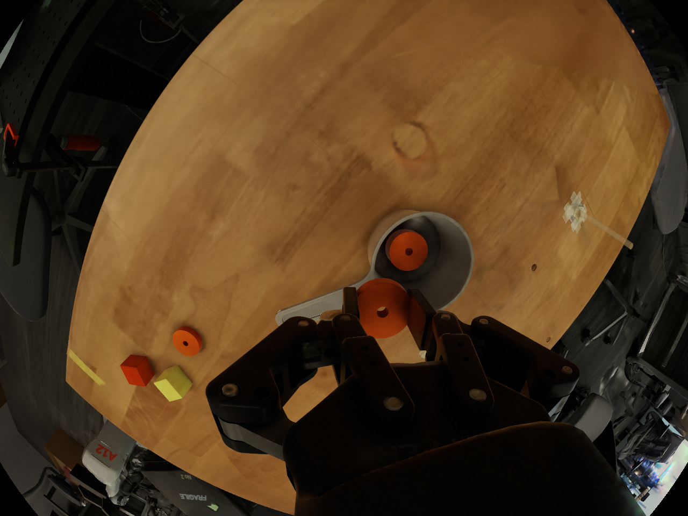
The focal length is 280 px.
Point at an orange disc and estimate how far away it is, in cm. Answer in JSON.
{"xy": [417, 241], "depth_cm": 23.9}
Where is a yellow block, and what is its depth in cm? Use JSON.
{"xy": [170, 384], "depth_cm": 26.7}
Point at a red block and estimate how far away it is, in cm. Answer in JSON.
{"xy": [141, 367], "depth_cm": 26.9}
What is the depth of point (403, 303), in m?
0.158
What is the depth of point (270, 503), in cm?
40.7
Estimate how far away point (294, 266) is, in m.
0.264
